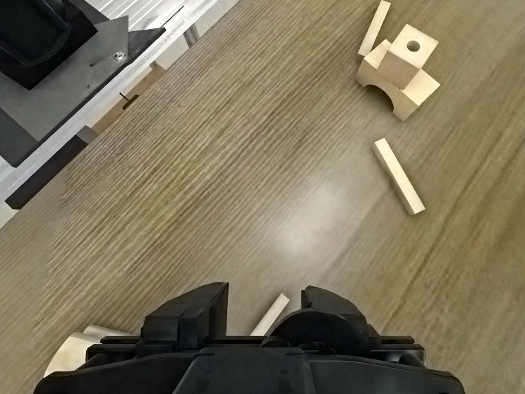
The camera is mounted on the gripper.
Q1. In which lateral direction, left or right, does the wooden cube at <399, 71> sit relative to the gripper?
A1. right

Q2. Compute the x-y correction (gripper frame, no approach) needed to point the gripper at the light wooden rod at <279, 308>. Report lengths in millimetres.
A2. It's 6 millimetres to the right and 25 millimetres down in the gripper's frame.

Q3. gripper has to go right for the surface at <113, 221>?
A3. no

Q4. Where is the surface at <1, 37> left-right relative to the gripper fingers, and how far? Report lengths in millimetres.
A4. Close to 209 millimetres to the left.

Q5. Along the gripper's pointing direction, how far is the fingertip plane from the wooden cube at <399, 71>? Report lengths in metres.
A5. About 0.07 metres.

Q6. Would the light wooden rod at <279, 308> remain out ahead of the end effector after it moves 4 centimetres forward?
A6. yes

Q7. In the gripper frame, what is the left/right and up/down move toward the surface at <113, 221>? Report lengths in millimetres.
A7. To line the gripper up with the surface at <113, 221> in its own frame, it should move 133 millimetres to the left and 40 millimetres up.

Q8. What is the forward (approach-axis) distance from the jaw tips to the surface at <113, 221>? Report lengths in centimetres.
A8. 10 centimetres along the approach axis.

